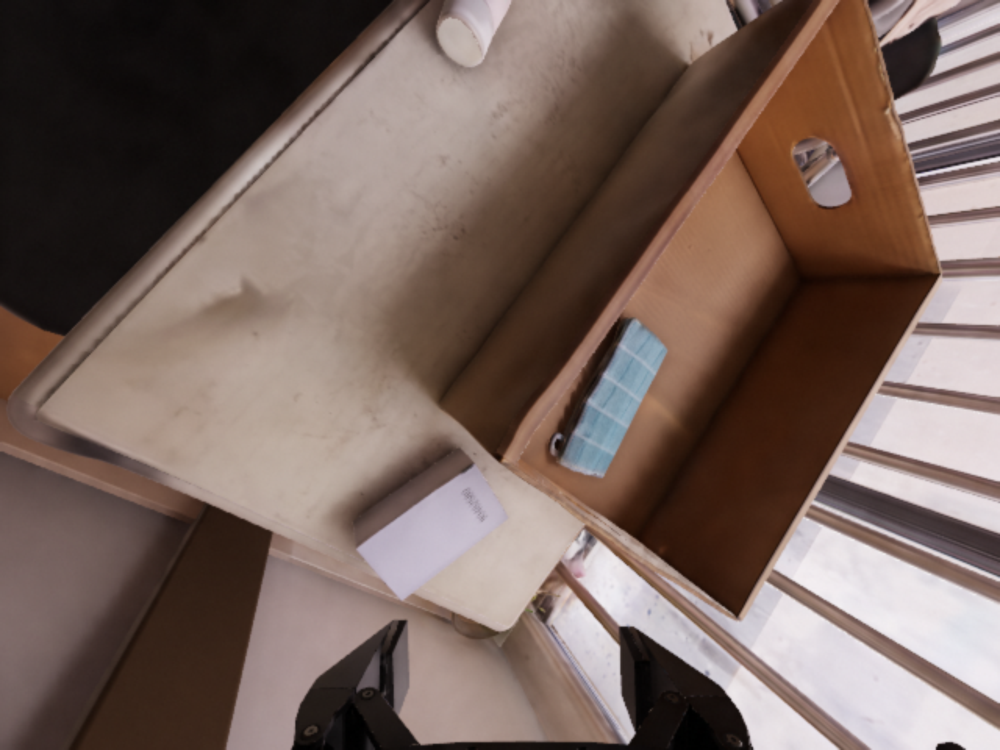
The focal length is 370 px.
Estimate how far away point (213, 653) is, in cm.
36.4
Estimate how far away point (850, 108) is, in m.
0.264
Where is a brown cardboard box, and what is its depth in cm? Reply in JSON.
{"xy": [803, 327], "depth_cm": 38.2}
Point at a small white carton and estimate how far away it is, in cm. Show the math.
Position in the image: (446, 489)
Edge pixels: (401, 487), (456, 560)
Span in pixels = √((456 − 401)² + (560 − 487)²) = 91 px
Physical span ≈ 6.4 cm
Depth = focal length × physical span / span in pixels = 370 × 6.4 / 91 = 26.0 cm
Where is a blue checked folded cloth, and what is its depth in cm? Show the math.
Position in the image: (616, 369)
Edge pixels: (570, 470), (644, 325)
Span in pixels = √((644 − 570)² + (470 − 325)²) = 163 px
Physical span ≈ 13.7 cm
Depth = focal length × physical span / span in pixels = 370 × 13.7 / 163 = 31.1 cm
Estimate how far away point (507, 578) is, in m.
0.325
